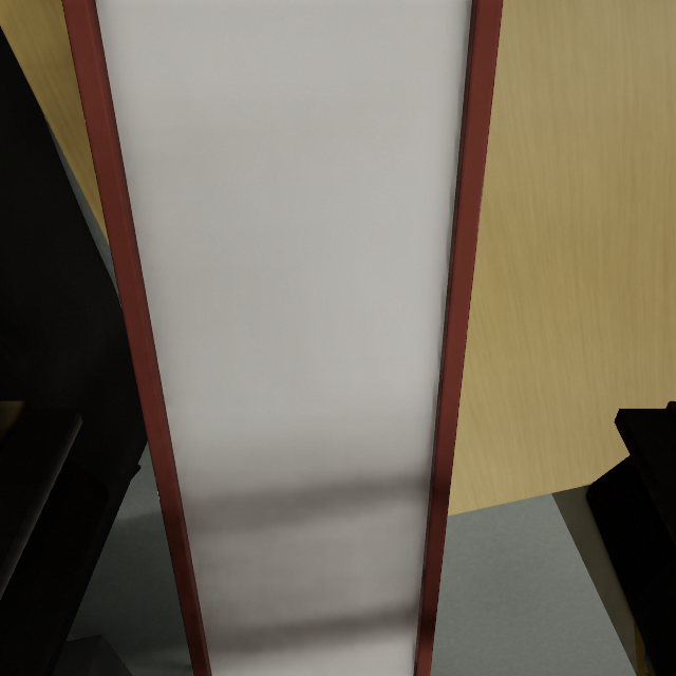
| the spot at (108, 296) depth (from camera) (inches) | 43.5 |
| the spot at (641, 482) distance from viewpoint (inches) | 3.6 |
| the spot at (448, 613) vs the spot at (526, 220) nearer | spot at (526, 220) |
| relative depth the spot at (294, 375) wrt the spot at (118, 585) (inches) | -57.3 |
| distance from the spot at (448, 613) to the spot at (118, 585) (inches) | 33.5 |
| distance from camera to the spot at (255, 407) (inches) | 3.1 |
